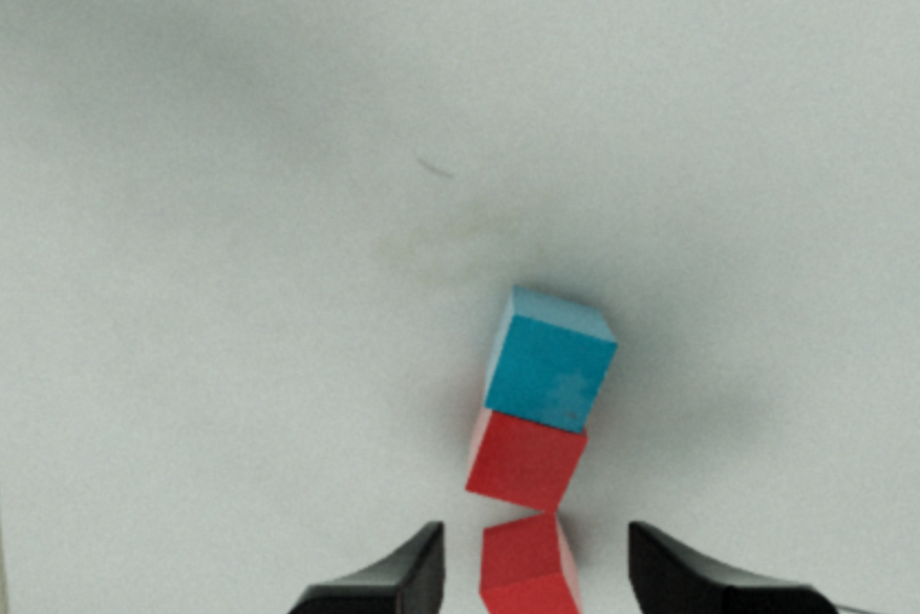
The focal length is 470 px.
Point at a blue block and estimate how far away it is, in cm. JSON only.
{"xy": [535, 354], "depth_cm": 17.1}
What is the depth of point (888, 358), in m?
0.210
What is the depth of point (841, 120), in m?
0.177
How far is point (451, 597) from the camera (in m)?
0.268
